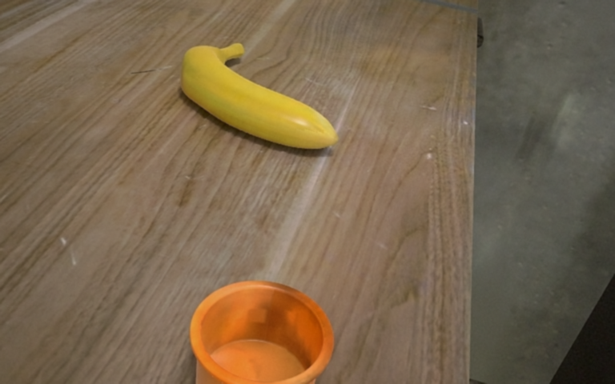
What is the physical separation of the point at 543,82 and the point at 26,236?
917mm

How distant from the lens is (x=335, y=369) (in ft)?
0.978

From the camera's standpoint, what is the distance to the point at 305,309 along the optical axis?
0.911ft

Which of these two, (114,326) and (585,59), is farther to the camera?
(585,59)

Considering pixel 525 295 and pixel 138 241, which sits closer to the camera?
pixel 138 241

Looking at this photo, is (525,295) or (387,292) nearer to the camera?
(387,292)

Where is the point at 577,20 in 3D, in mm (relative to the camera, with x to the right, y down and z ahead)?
(425, -270, 983)

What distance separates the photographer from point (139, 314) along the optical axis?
0.306 meters

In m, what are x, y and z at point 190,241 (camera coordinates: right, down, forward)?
(-0.067, 0.028, 0.356)

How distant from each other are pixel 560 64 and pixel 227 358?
0.909 meters

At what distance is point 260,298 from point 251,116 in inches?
7.38

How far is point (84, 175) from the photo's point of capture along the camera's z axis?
0.391 m

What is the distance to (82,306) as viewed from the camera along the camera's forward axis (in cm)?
30.5

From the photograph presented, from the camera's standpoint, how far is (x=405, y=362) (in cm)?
30.8

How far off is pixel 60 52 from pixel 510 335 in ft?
3.656

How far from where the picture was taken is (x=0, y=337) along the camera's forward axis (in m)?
0.283

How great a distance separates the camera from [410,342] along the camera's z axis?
0.320 meters
